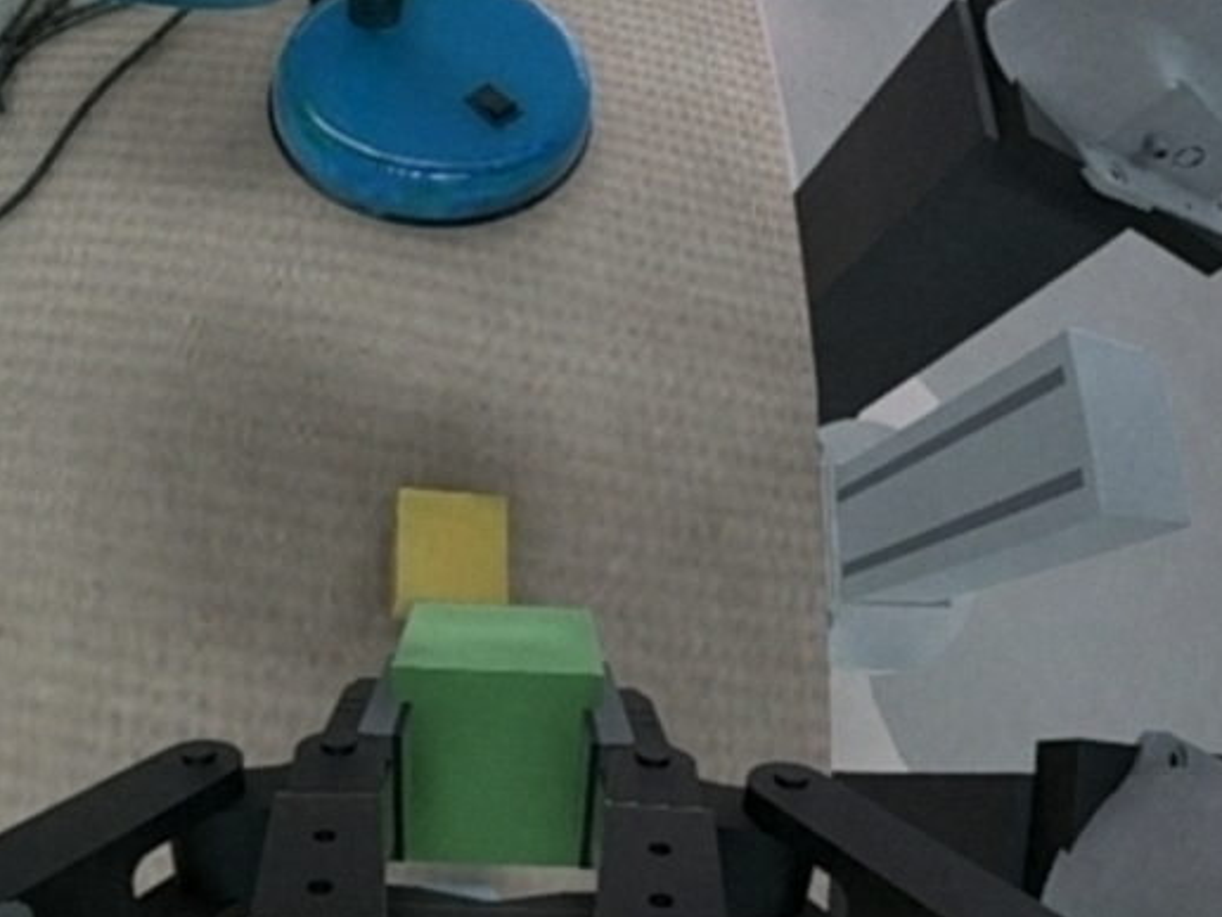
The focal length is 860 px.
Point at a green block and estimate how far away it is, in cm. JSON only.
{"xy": [524, 674], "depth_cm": 13.1}
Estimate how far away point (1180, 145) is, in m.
0.372
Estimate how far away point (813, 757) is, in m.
0.311
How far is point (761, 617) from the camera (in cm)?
31.8
